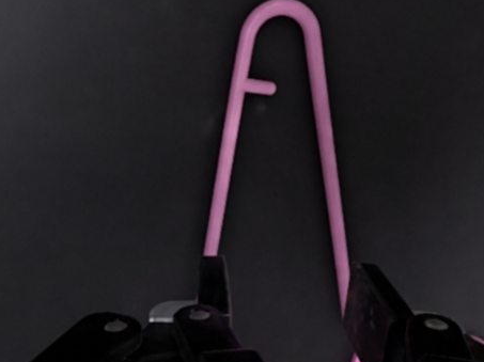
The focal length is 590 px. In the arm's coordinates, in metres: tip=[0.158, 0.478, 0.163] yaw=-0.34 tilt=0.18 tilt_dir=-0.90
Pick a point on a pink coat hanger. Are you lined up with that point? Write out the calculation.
Pink coat hanger: pixel (225, 154)
Going straight down, the gripper lands at: (208, 157)
Error right in the picture: about 0.007 m
Error up in the picture: about 0.004 m
Picture right, in the arm's axes = (cos(yaw), sin(yaw)) = (cos(-0.34), sin(-0.34)) = (0.943, -0.333)
Picture up, in the arm's axes = (-sin(yaw), cos(yaw)) = (0.333, 0.943)
Move = error right * picture right + error up * picture up = 0.007 * (0.943, -0.333) + 0.004 * (0.333, 0.943) = (0.008, 0.001) m
Goal = tip + move = (0.158, 0.478) + (0.008, 0.001) = (0.166, 0.479) m
Distance to move = sqrt(0.008^2 + 0.001^2) = 0.008 m
Lined up (within 0.02 m)? 0.008 < 0.02, so yes
